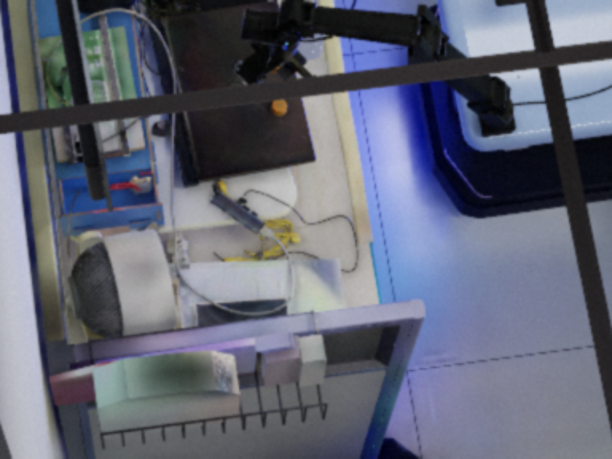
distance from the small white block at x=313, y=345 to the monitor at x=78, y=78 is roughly 0.65 m
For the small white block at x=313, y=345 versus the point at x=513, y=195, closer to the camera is the small white block at x=313, y=345.
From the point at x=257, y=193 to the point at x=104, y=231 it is 0.32 m.
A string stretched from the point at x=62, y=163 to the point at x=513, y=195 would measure 1.27 m.
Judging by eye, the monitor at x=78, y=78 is 4.02 m from the camera.
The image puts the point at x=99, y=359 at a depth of 3.88 m.
